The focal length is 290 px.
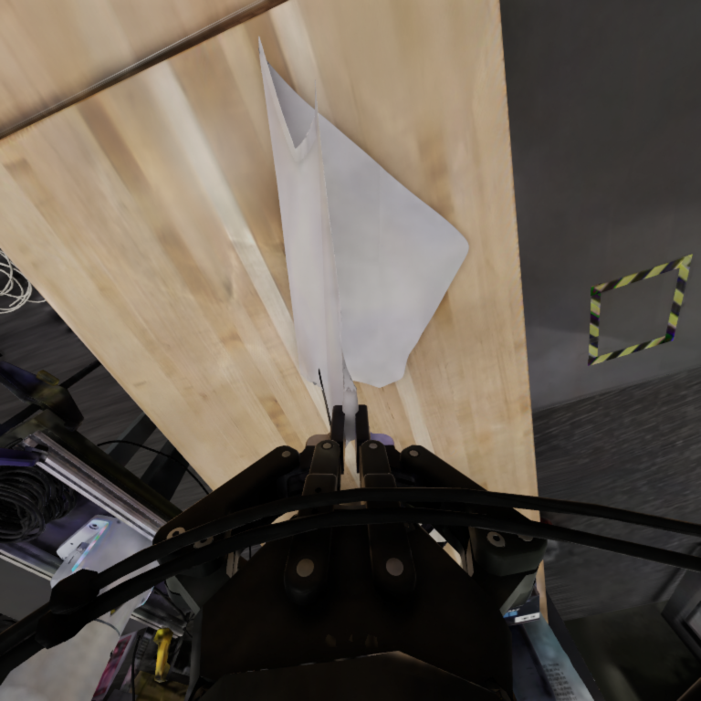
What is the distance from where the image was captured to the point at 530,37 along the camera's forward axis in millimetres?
1015

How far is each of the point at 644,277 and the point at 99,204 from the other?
2.096 m

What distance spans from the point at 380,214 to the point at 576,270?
1.541m

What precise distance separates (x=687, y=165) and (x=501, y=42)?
167.6cm

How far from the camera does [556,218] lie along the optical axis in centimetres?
129.7

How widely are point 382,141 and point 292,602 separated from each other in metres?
0.375

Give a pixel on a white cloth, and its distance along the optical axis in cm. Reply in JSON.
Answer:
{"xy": [392, 242], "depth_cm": 34.8}

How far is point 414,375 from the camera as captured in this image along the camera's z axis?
17.50 inches

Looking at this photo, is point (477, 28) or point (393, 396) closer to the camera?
point (477, 28)

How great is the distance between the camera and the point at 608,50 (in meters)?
1.041

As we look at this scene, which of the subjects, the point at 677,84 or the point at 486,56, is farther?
the point at 677,84

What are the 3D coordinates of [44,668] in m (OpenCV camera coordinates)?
(-0.404, 0.420, 0.380)

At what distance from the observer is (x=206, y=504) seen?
0.343 feet

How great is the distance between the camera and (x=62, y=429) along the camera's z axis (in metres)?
0.463

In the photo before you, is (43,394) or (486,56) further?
(43,394)

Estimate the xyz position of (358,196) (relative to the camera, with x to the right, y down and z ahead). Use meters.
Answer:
(0.009, -0.171, 0.320)

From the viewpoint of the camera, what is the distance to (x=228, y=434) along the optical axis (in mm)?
479

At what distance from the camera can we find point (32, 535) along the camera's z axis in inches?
19.22
